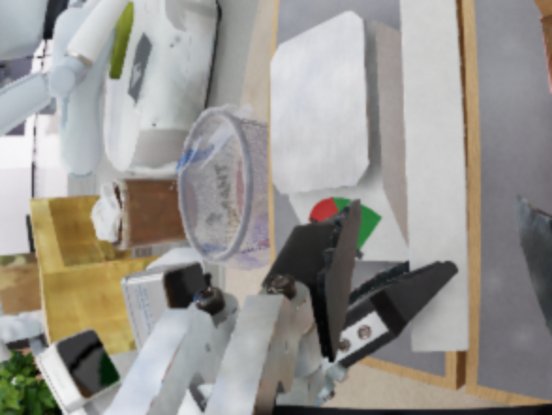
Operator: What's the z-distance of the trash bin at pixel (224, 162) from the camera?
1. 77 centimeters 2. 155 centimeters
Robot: 1
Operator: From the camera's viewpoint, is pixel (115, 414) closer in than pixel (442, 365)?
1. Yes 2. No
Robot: 1
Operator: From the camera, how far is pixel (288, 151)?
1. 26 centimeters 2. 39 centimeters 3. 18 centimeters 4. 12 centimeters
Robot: 2
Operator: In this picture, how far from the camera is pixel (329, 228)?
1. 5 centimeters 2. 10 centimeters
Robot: 2
